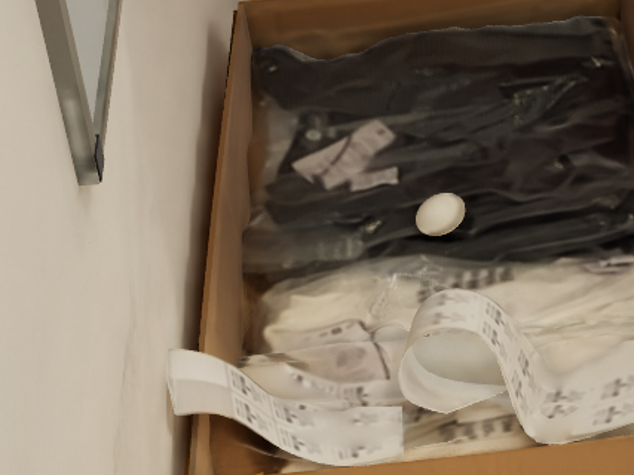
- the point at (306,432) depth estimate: 6.2 ft.
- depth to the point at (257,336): 6.7 ft.
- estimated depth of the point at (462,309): 6.1 ft.
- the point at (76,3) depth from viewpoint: 5.0 ft.
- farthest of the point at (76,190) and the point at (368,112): The point at (368,112).
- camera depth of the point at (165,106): 6.4 ft.
